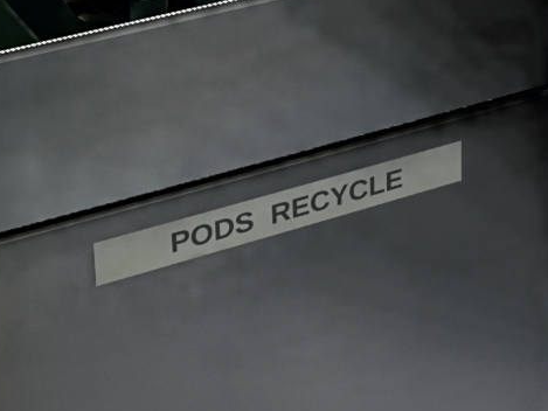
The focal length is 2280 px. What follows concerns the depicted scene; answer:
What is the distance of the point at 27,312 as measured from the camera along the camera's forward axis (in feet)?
1.863

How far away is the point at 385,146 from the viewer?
614 mm

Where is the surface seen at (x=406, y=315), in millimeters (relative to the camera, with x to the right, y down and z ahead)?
(37, 31, 640)

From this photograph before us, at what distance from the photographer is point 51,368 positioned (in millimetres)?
578

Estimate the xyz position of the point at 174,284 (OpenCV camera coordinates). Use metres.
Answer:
(-0.026, 0.020, 0.590)

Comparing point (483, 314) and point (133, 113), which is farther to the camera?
point (483, 314)

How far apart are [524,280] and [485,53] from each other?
0.248 ft

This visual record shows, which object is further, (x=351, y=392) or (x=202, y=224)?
(x=351, y=392)

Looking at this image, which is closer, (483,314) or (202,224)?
(202,224)

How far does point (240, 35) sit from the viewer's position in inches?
22.63

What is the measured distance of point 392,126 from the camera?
2.012ft

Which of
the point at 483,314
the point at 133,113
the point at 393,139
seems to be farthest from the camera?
the point at 483,314

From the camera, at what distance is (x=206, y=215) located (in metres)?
0.588

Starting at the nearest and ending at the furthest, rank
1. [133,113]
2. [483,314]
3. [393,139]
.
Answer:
[133,113] < [393,139] < [483,314]

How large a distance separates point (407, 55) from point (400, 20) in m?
0.011

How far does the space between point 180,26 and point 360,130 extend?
0.068 metres

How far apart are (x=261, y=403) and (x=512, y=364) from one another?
8.9 centimetres

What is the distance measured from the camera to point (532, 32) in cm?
63.0

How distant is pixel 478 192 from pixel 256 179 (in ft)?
0.253

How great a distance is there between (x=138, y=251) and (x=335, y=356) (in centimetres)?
7.8

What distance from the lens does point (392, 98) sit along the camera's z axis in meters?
0.610

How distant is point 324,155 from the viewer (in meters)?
0.604

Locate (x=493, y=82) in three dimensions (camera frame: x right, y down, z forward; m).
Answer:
(0.060, -0.034, 0.628)
